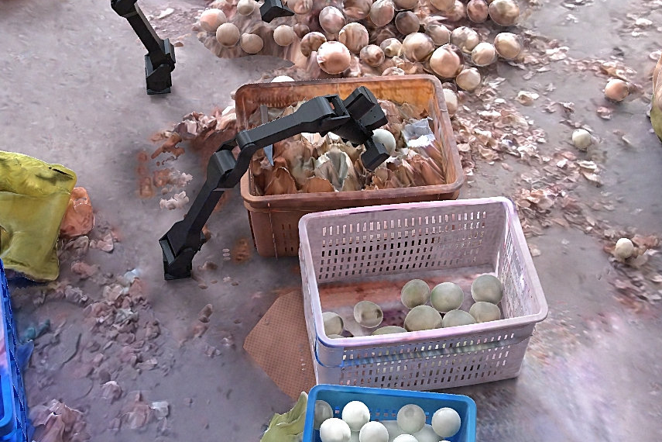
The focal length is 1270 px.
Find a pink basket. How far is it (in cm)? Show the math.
Location: (363, 226)
Edge pixels: (303, 306), (541, 285)
Span in the image = √((541 - 303)² + (306 - 285)²) = 239 px
Real span ≈ 54.3 cm
Depth = focal length × real span / span in the image = 1270 × 54.3 / 239 = 288.5 cm
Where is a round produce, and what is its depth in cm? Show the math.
Location: (492, 287)
Edge pixels: (471, 289), (502, 289)
Span in the image = 502 - 471 = 31 px
Real span ≈ 7.5 cm
Depth = focal length × real span / span in the image = 1270 × 7.5 / 31 = 307.3 cm
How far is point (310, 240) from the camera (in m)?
3.014
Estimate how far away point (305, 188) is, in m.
3.115
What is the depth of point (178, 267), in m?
3.089
